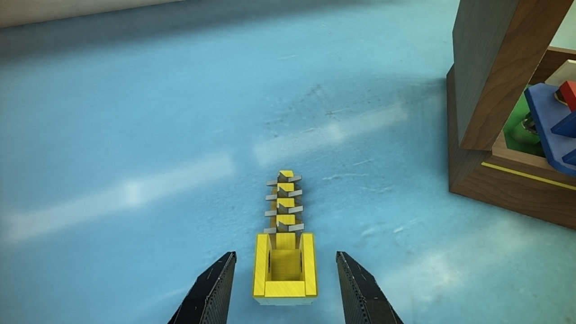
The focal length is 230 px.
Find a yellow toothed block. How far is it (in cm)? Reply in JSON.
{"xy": [295, 265], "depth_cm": 10.3}
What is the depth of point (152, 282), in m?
0.126
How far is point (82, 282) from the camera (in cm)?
12.6
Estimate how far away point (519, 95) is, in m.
0.097
